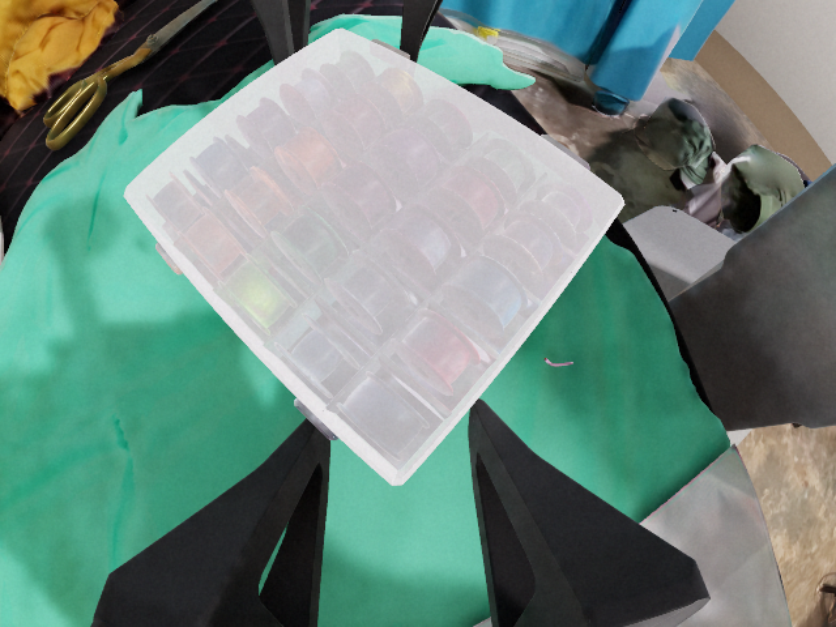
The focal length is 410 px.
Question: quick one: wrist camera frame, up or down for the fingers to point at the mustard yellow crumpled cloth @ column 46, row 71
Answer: Up

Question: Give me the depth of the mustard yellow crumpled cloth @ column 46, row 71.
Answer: 226 millimetres

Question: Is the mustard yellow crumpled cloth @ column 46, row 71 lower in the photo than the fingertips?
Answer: No

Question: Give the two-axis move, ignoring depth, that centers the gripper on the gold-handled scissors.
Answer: Left 289 millimetres, up 108 millimetres

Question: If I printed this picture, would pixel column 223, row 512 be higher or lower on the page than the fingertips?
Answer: Lower

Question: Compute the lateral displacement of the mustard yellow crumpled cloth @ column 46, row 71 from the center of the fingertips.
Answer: Left 332 millimetres

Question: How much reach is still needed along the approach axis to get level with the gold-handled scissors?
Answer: 208 millimetres

